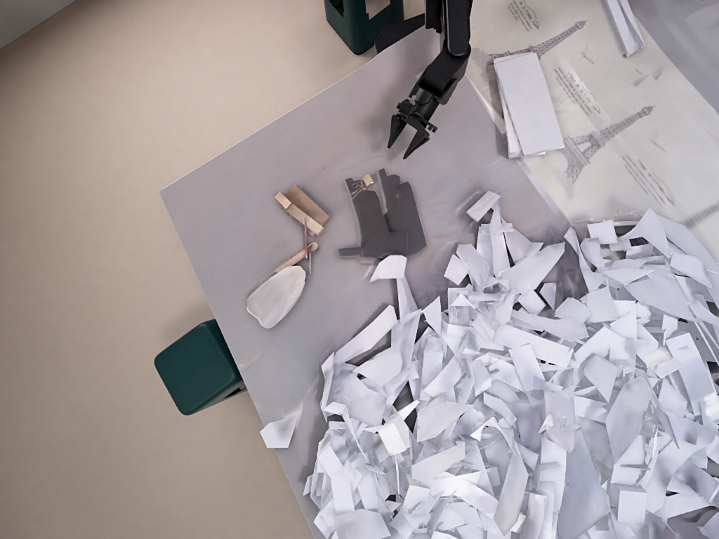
how wide would u say the folded white paper near (x=525, y=109) is
I need it in metres. Digits only.

0.110

